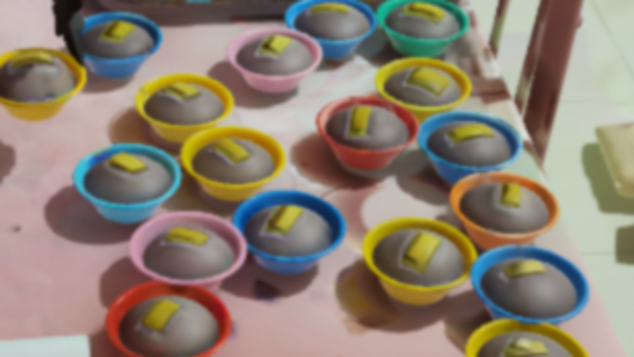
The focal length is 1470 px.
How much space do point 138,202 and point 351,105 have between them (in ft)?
0.67

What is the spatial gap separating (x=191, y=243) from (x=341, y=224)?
10.7 centimetres

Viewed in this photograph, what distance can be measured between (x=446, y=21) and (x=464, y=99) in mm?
113

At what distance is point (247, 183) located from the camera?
3.439 ft

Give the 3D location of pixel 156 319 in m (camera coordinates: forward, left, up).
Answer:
(0.904, 0.099, -0.087)

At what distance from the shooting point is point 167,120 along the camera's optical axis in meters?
1.10

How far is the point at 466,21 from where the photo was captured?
1.24 meters

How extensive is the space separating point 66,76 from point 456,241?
30.1cm

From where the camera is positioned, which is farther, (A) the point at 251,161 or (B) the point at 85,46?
(B) the point at 85,46

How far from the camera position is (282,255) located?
0.98 m

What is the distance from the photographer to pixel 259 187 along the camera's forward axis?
105.5 centimetres

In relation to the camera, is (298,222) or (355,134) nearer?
(298,222)

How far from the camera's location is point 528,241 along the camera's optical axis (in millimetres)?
1024

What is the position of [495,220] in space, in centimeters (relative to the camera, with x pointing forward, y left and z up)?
(101.9, -12.2, -2.9)

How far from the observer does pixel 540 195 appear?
1054 millimetres

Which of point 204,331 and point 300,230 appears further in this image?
point 300,230

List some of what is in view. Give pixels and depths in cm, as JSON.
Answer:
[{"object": "yellow container", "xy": [202, 136], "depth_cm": 108.5}, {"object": "blue container", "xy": [532, 273], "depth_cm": 96.4}, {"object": "pink container", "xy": [282, 83], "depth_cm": 116.4}, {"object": "gray cake", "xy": [46, 78], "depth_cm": 103.6}]

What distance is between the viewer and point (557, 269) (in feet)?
3.22
